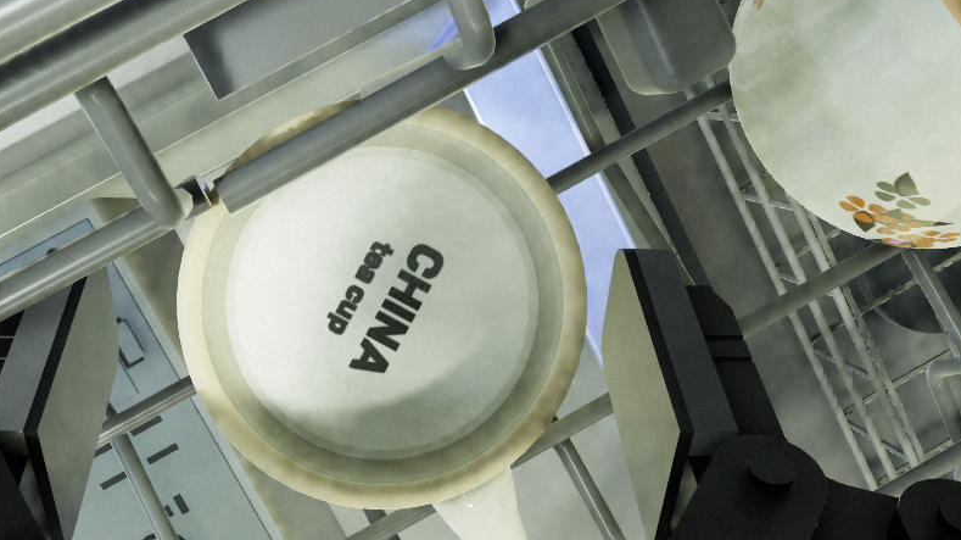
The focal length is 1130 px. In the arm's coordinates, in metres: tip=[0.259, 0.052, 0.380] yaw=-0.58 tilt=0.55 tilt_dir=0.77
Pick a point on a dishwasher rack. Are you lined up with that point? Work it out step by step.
Dishwasher rack: pixel (875, 376)
Spot straight below the gripper: (257, 171)
Error right in the picture: about 0.272 m
Error up in the picture: about -0.088 m
Picture right, in the arm's axes = (cos(yaw), sin(yaw)) = (cos(-0.58), sin(-0.58)) = (0.836, -0.548)
Picture up, in the arm's axes = (-sin(yaw), cos(yaw)) = (0.548, 0.836)
Move = error right * picture right + error up * picture up = 0.272 * (0.836, -0.548) + (-0.088) * (0.548, 0.836) = (0.179, -0.223) m
New position = tip + move = (0.259, 0.052) + (0.179, -0.223) = (0.438, -0.171) m
Distance to move = sqrt(0.179^2 + (-0.223)^2) = 0.286 m
Lined up (within 0.02 m)? 0.286 >= 0.02, so no
